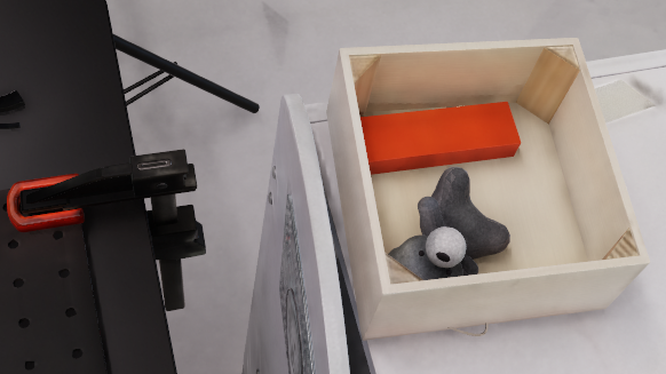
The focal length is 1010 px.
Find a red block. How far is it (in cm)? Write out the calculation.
Position in the image: (388, 143)
Opposite edges: (437, 108), (444, 165)
Apparent size = sqrt((444 - 437)^2 + (165 - 108)^2) = 57 px
True size: about 3.1 cm
Depth = focal length * true size / apparent size = 1010 * 3.1 / 57 = 54.9 cm
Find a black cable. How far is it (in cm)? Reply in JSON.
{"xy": [2, 105], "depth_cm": 65.0}
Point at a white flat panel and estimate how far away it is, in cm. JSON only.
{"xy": [298, 229], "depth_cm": 51.4}
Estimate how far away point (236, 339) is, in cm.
131.4
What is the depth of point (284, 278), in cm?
56.4
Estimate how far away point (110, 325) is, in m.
0.598
